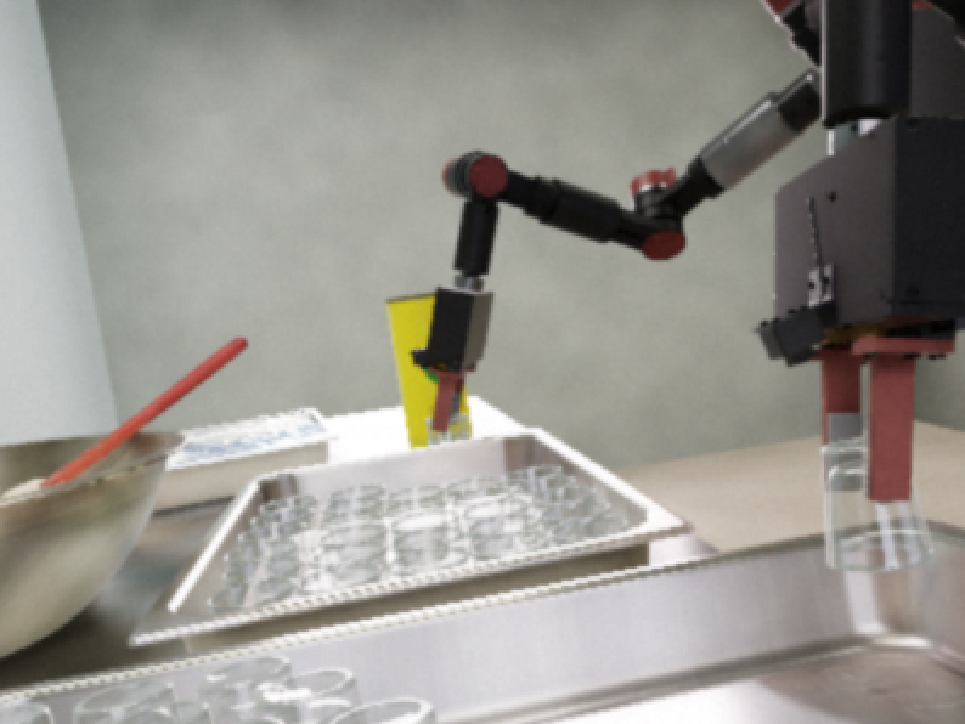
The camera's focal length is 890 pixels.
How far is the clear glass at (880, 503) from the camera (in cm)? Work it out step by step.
Physical size ≈ 4.6 cm
Edges: (824, 508), (921, 501)
Size in pixels = sqrt((921 - 824)^2 + (508 - 501)^2) = 97 px
Distance = focal length * physical size / size in pixels = 890 * 4.6 / 97 = 42.2 cm
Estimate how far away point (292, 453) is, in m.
1.243
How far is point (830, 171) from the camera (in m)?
0.445
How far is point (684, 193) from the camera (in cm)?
118.5
